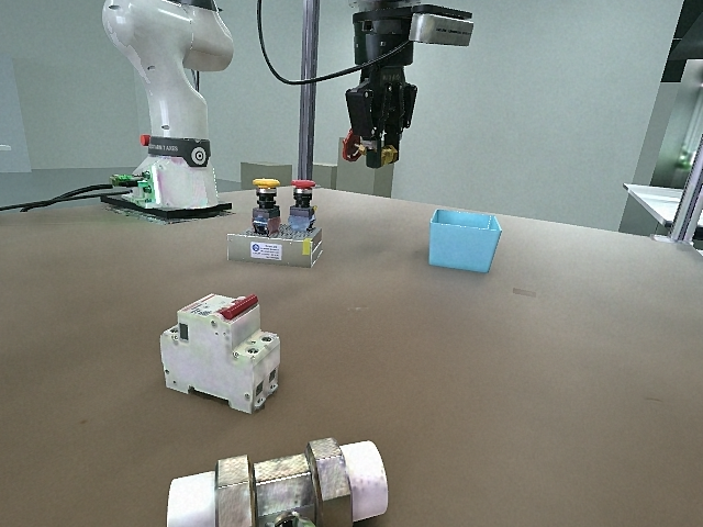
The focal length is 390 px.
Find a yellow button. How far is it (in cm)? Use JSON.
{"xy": [268, 215], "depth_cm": 56.6}
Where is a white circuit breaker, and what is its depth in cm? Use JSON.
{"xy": [218, 342], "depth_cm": 25.9}
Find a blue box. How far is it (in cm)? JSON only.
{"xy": [477, 239], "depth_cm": 59.2}
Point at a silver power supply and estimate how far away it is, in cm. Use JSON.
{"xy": [277, 249], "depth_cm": 56.8}
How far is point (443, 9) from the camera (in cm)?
40.9
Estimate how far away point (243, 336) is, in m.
0.268
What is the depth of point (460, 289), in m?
0.532
